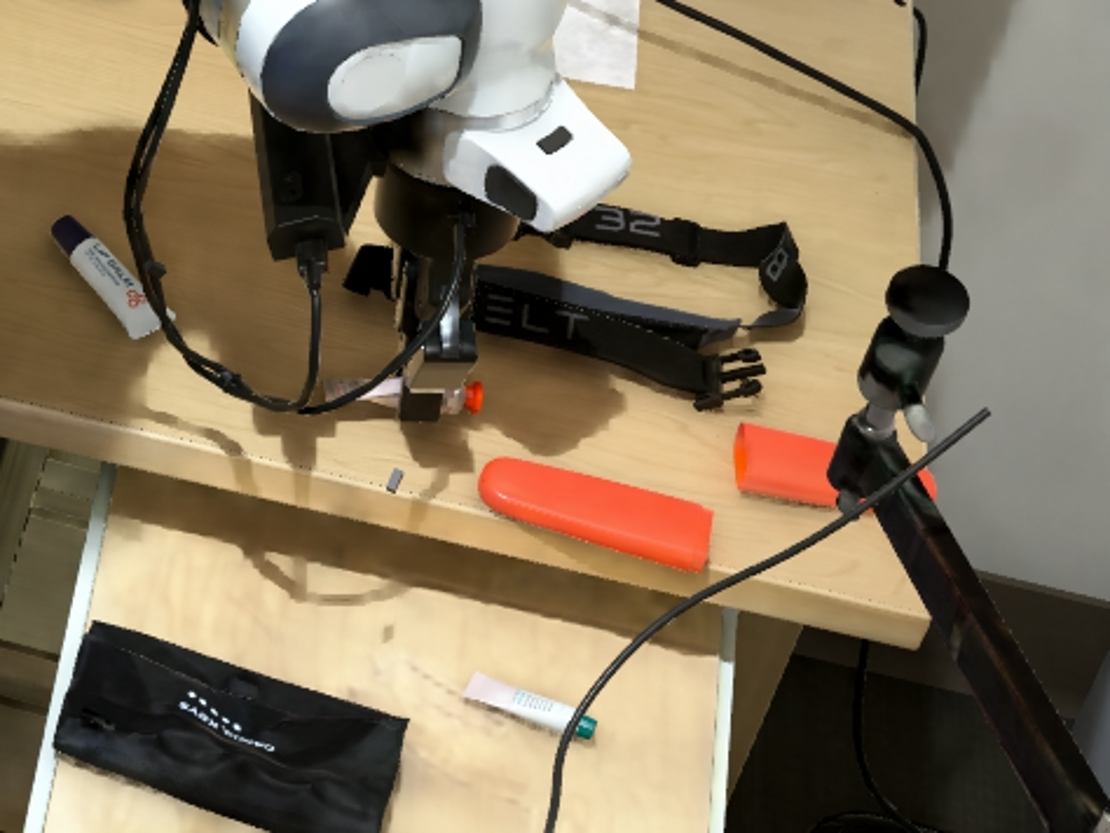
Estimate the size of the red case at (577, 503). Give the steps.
True span ≈ 12.2 cm
Edges: (480, 475), (709, 542)
Span in the image = √((709 − 480)² + (542 − 475)²) = 239 px
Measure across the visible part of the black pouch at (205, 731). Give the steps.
True span ≈ 16.7 cm
Edges: (68, 687), (390, 792)
Span in the image = √((390 − 68)² + (792 − 687)²) = 339 px
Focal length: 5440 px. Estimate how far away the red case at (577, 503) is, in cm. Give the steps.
Distance = focal length × true span / span in the image = 5440 × 12.2 / 239 = 277.7 cm
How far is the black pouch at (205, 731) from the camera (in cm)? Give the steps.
Distance = focal length × true span / span in the image = 5440 × 16.7 / 339 = 268.0 cm
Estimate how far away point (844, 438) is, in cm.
237.8
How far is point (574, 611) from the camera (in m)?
2.863
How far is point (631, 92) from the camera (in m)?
3.101
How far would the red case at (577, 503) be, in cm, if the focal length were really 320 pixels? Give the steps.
Distance = focal length × true span / span in the image = 320 × 12.2 / 239 = 16.3 cm
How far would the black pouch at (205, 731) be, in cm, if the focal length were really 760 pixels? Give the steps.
Distance = focal length × true span / span in the image = 760 × 16.7 / 339 = 37.4 cm
